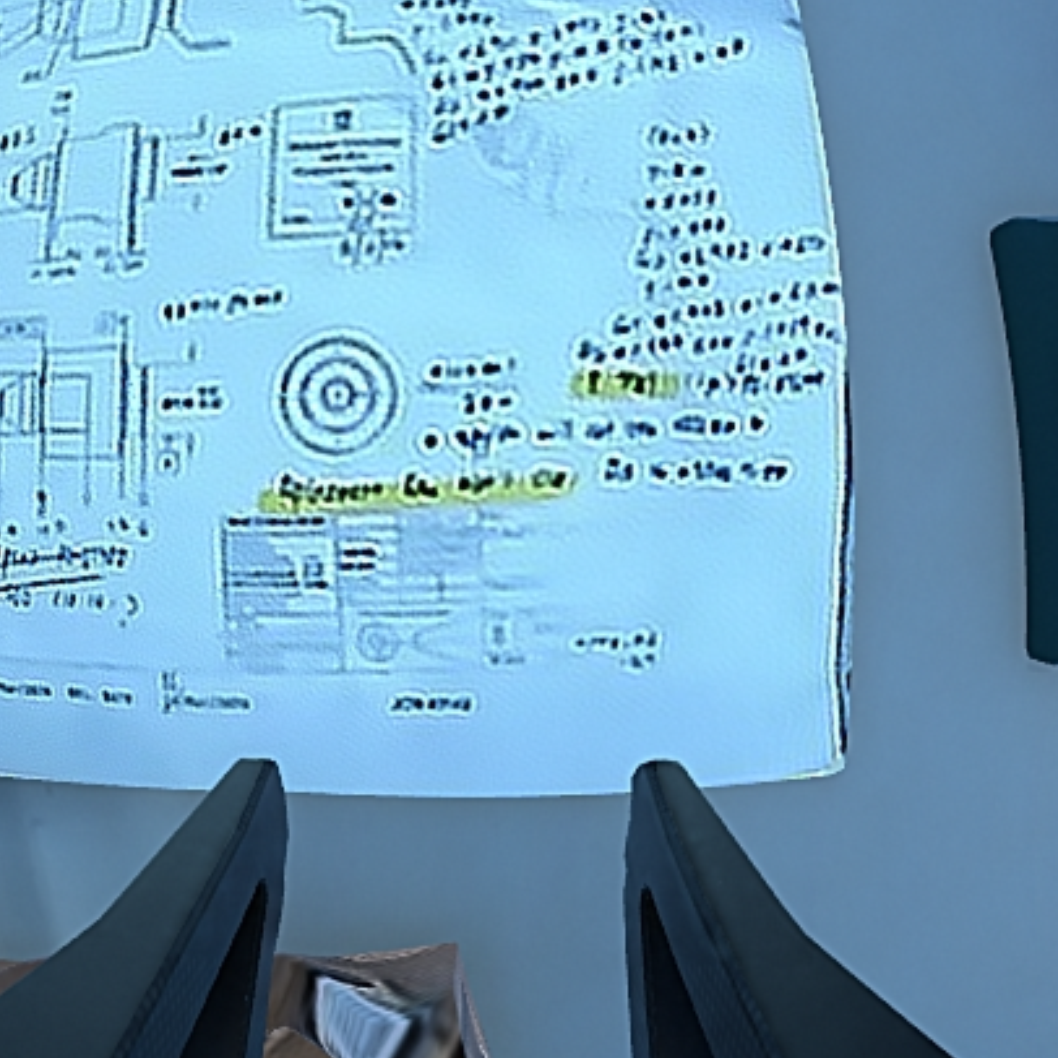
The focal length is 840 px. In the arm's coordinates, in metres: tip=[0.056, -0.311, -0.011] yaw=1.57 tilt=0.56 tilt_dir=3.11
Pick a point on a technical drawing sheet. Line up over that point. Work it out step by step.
Technical drawing sheet: pixel (452, 160)
Where the gripper would land: (454, 686)
Error right in the image ≈ -0.002 m
Error up in the image ≈ 0.101 m
Image right, in the arm's axes = (cos(yaw), sin(yaw)) = (cos(1.57), sin(1.57)) = (0.001, 1.000)
Image up, in the arm's axes = (-sin(yaw), cos(yaw)) = (-1.000, 0.001)
Move = error right × image right + error up × image up = -0.002 × (0.001, 1.000) + 0.101 × (-1.000, 0.001) = (-0.101, -0.002) m
Goal = tip + move = (0.056, -0.311) + (-0.101, -0.002) = (-0.045, -0.313) m
Length of the move = √((-0.101)² + (-0.002)²) = 0.101 m
Lined up already (within 0.02 m)? 0.101 ≥ 0.02, so no
